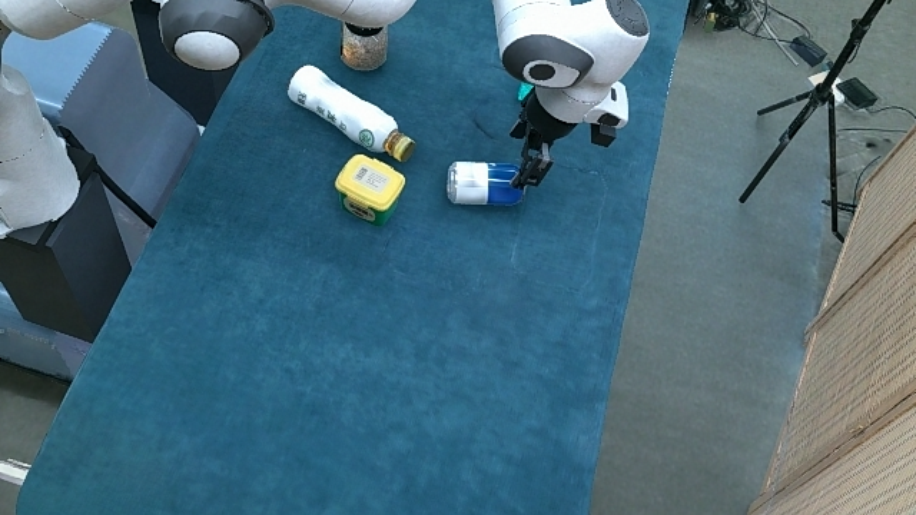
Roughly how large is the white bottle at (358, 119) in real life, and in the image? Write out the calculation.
Real size ≈ 20.1 cm
Edge pixels: (292, 76), (396, 144)
Apparent size = sqrt((396 - 292)^2 + (144 - 76)^2) = 124 px
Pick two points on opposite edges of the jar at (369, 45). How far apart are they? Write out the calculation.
Real size ≈ 7.6 cm
Edge pixels: (340, 45), (387, 45)
Apparent size = 387 - 340 = 47 px
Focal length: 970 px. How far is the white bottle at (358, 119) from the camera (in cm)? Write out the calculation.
Depth = focal length * real size / apparent size = 970 * 20.1 / 124 = 157.2 cm
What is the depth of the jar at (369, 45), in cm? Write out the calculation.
Depth = focal length * real size / apparent size = 970 * 7.6 / 47 = 156.9 cm
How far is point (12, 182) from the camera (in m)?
1.310
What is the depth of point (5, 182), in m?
1.306
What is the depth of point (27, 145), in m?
1.276
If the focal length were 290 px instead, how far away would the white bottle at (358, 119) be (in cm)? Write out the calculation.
Depth = focal length * real size / apparent size = 290 * 20.1 / 124 = 47.0 cm
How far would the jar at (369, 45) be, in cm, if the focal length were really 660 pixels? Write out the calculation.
Depth = focal length * real size / apparent size = 660 * 7.6 / 47 = 106.7 cm
